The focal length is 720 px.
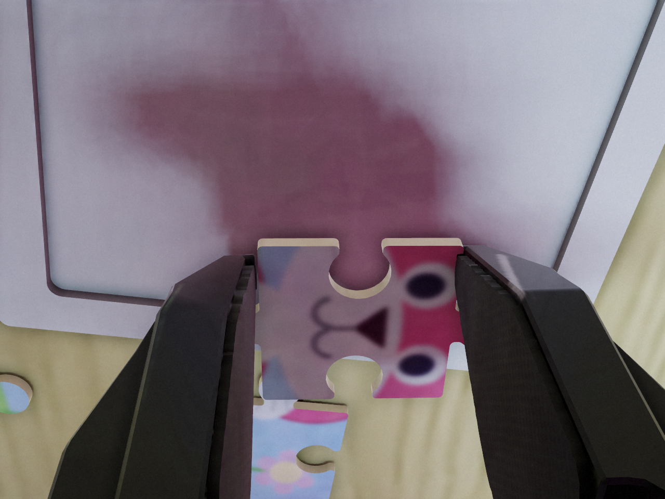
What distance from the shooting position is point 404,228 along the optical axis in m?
0.128

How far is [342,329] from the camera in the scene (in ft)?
0.369

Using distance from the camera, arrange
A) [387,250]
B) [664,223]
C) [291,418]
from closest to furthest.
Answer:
[387,250]
[664,223]
[291,418]

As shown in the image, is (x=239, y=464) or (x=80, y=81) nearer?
(x=239, y=464)

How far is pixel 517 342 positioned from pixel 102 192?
77 millimetres

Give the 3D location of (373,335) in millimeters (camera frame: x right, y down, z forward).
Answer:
(7, 14, 113)

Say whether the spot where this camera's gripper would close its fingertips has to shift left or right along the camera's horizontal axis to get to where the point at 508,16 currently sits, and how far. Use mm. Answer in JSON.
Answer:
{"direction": "right", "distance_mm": 22}

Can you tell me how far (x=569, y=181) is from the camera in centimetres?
12.4

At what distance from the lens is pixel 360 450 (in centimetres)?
16.4

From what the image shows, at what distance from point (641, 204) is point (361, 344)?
58 millimetres

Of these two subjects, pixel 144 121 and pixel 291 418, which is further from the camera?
pixel 291 418

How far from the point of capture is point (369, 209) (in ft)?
0.413

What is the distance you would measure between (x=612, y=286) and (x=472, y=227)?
0.110 ft

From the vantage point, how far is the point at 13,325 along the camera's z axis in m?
0.135

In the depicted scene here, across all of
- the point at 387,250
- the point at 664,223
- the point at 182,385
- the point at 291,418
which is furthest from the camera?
the point at 291,418

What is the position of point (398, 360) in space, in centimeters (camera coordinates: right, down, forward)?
(1.1, 1.8, 11.7)

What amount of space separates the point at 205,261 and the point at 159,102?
1.21 inches

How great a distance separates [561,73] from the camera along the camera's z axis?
113 millimetres

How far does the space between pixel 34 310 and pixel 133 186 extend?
32mm

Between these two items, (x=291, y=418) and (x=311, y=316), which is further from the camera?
(x=291, y=418)

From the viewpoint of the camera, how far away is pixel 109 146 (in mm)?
118

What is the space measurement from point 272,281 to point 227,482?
0.045 m

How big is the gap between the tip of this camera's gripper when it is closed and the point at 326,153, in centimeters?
2.2

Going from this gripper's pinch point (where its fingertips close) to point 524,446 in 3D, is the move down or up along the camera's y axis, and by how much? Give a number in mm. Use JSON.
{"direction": "down", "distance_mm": 17}

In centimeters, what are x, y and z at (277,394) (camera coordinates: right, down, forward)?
(-0.9, 2.4, 11.9)

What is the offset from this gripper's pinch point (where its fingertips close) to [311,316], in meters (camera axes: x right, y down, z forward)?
(-0.007, 0.007, 0.001)

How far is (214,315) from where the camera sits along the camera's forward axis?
2.97 inches
